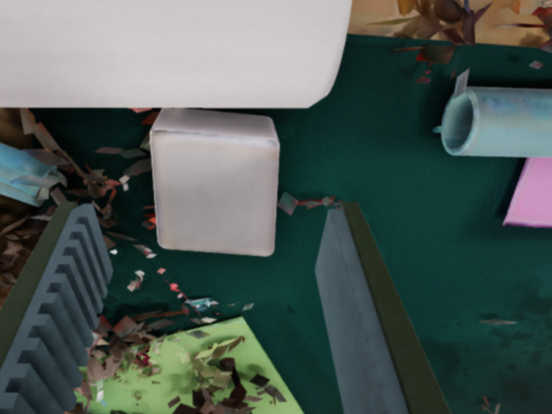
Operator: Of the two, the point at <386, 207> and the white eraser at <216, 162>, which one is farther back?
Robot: The point at <386, 207>
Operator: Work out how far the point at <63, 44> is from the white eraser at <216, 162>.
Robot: ~2.0 in
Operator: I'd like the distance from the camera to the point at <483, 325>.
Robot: ~7.6 in
